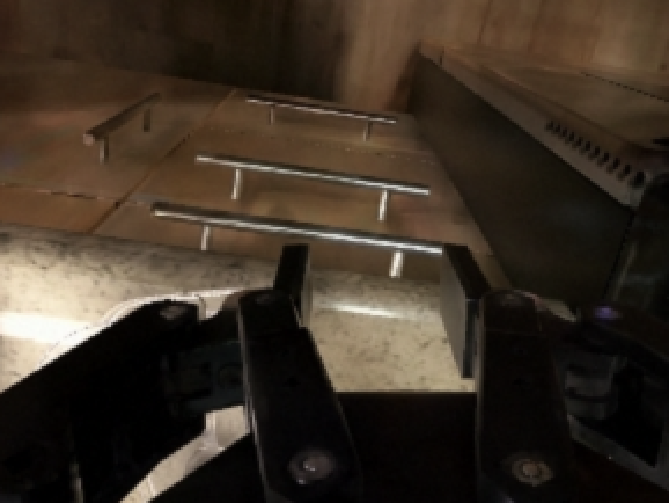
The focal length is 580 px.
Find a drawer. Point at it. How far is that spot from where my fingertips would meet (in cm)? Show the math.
Where the fingertips would meet: at (374, 276), depth ≈ 17.1 cm
Drawer: at (267, 121), depth ≈ 81.2 cm
Ahead = object depth - fingertip depth = 81.2 - 17.1 = 64.1 cm
Right of the fingertips ≈ -11.5 cm
Down from the fingertips ≈ -14.1 cm
Distance = √(ahead² + right² + down²) = √(64.1² + (-11.5)² + (-14.1)²) = 66.6 cm
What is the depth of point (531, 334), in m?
0.099
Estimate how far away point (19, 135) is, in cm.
58.5
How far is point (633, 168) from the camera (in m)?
0.294
